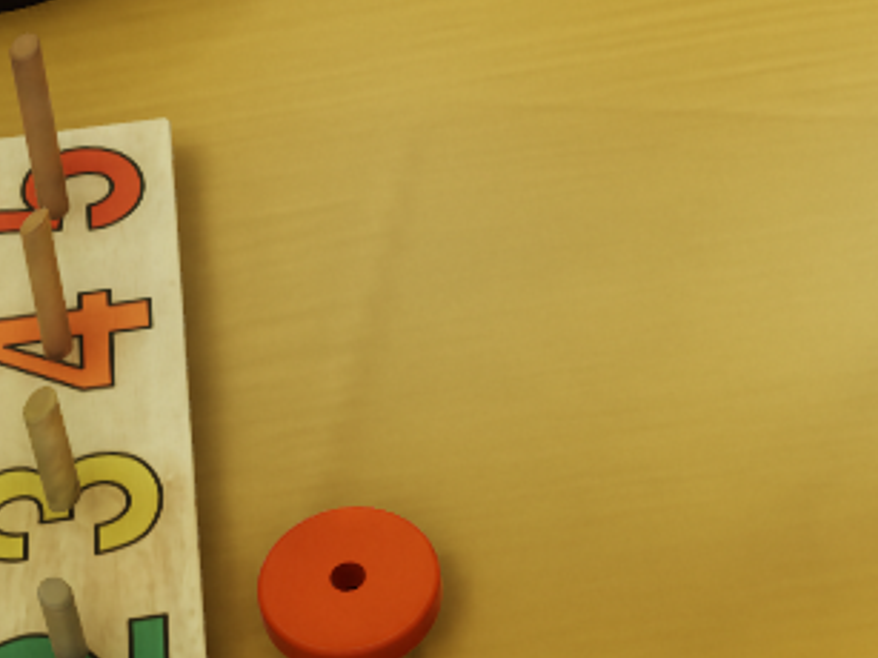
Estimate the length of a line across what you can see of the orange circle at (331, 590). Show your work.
True size ≈ 3.8 cm
Endpoints: (257, 590), (443, 590)
Apparent size = 443 − 257 = 186 px
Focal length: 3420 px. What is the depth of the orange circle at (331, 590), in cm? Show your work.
Distance = focal length × true size / apparent size = 3420 × 3.8 / 186 = 69.9 cm
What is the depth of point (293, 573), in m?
0.71
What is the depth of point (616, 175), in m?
0.81
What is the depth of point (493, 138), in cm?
81.4
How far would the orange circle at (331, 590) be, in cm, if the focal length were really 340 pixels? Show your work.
Distance = focal length × true size / apparent size = 340 × 3.8 / 186 = 6.9 cm
